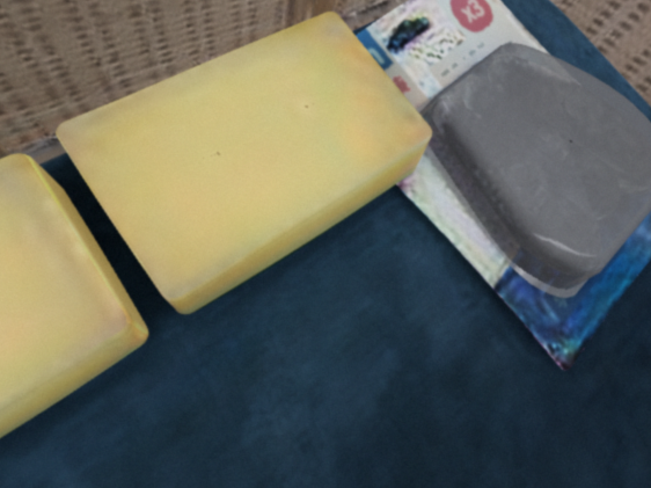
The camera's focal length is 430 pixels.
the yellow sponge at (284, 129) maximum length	10.6 cm
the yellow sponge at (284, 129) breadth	7.1 cm
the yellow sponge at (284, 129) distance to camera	14.4 cm
